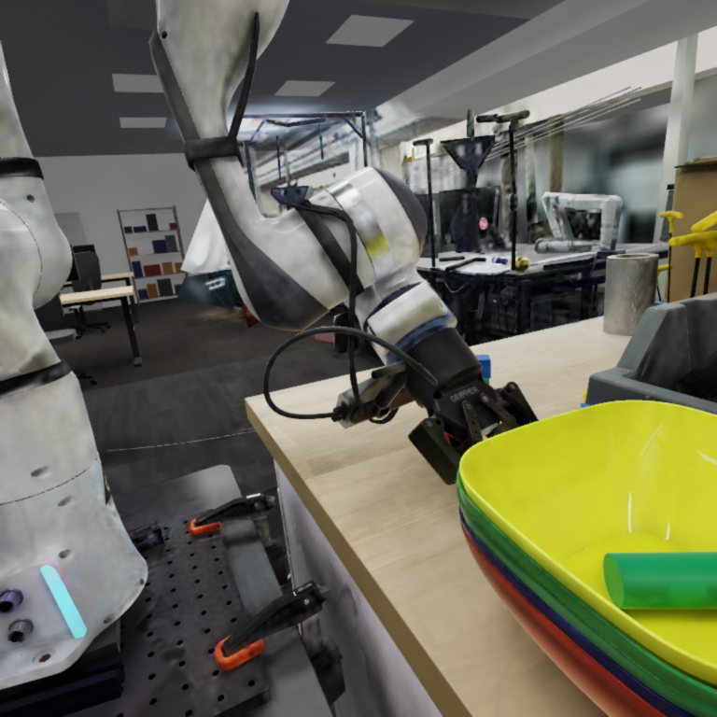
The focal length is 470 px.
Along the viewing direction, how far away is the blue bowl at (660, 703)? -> 0.174 meters
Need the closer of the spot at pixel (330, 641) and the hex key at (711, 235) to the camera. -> the spot at pixel (330, 641)
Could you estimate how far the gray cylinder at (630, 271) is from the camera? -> 0.927 meters
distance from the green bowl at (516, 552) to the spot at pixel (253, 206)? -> 0.321 meters
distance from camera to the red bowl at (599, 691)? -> 0.205 meters
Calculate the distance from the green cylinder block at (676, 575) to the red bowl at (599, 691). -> 0.093 meters
